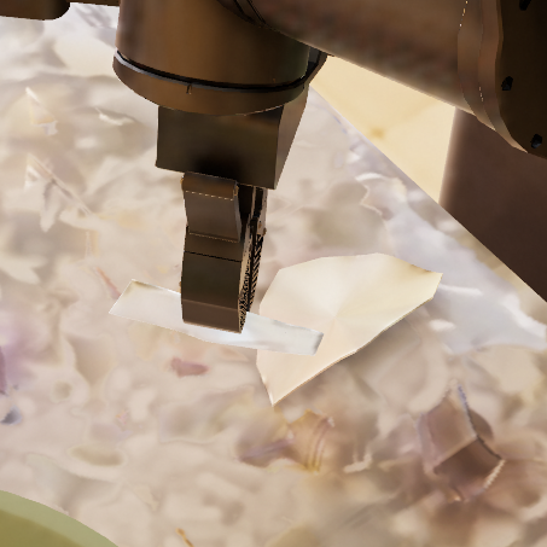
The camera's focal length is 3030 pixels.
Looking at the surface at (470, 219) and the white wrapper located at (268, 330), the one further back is the surface at (470, 219).
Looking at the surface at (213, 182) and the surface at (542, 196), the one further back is the surface at (542, 196).
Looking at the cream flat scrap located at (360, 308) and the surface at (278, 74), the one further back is the cream flat scrap located at (360, 308).
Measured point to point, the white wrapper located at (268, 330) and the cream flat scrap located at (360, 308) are thirteen centimetres apart.
